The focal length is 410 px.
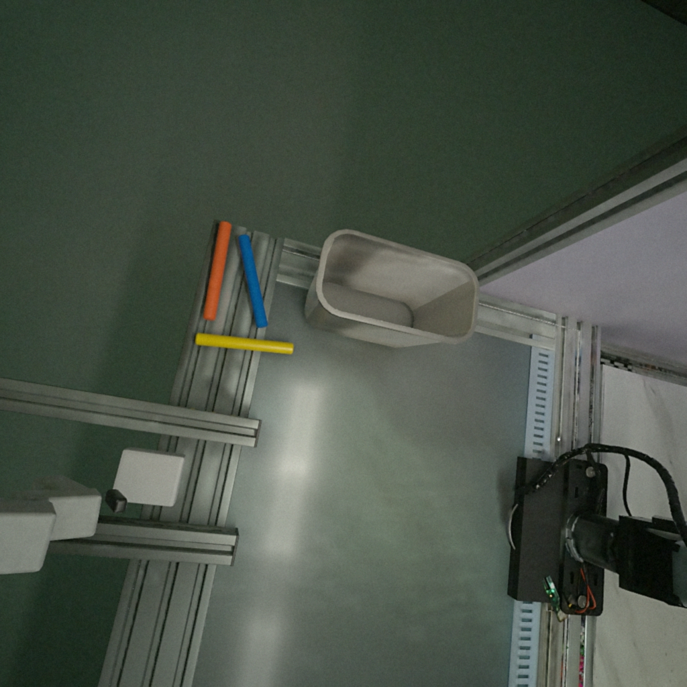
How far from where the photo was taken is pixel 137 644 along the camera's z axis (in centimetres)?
41.3

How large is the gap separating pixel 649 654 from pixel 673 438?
1.043 ft

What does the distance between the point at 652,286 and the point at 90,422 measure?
65.1cm

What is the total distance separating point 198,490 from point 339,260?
0.985 ft

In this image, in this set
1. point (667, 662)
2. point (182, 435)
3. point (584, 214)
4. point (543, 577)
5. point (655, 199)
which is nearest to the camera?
point (655, 199)

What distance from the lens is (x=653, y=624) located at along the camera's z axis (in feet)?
1.96

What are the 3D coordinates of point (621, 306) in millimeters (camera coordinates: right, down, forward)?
(390, -52, 572)

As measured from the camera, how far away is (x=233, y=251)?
50.5 cm

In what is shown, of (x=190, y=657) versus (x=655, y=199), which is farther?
(x=190, y=657)

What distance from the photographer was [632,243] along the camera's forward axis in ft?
1.38

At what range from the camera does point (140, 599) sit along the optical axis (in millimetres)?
420

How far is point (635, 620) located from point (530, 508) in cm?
24.8

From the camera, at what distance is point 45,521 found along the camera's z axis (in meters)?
0.24

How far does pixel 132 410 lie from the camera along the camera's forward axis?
1.377ft

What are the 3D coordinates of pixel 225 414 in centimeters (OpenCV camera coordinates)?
(-12.6, 7.7, 43.8)

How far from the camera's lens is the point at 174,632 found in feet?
1.39

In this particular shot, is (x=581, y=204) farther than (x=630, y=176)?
Yes
